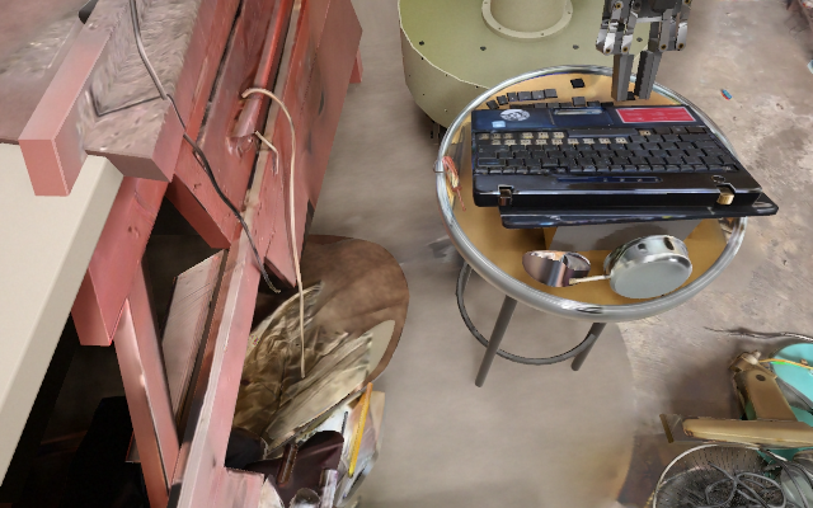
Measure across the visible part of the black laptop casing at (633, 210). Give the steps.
Real size ≈ 27.7 cm
Opposite edges: (499, 216), (777, 205)
Size in the image = √((777 − 499)² + (216 − 205)²) = 278 px
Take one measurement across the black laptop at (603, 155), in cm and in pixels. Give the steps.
Real size ≈ 27.7 cm
Opposite edges: (471, 155), (734, 155)
Size in the image = 734 − 471 = 263 px
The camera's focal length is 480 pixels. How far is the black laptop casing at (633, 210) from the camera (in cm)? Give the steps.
Depth = focal length × real size ÷ size in the image = 480 × 27.7 ÷ 278 = 47.8 cm
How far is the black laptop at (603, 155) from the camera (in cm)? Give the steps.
Depth = focal length × real size ÷ size in the image = 480 × 27.7 ÷ 263 = 50.6 cm
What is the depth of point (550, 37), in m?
1.003
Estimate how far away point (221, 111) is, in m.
0.557
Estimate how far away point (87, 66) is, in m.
0.355
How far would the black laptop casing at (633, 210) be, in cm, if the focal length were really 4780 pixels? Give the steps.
Depth = focal length × real size ÷ size in the image = 4780 × 27.7 ÷ 278 = 476.3 cm
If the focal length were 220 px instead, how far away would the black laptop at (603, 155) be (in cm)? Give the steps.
Depth = focal length × real size ÷ size in the image = 220 × 27.7 ÷ 263 = 23.2 cm
